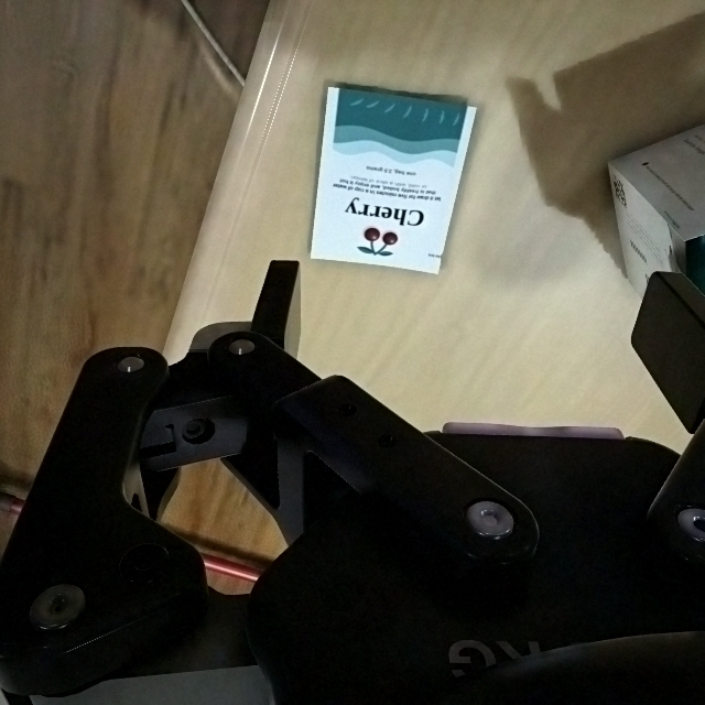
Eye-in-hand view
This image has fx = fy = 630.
distance camera the spot at pixel (x=38, y=448)
Answer: 141.5 cm
distance camera the spot at pixel (x=603, y=438)
Answer: 10.2 cm
distance camera the spot at pixel (x=510, y=443)
Answer: 10.0 cm
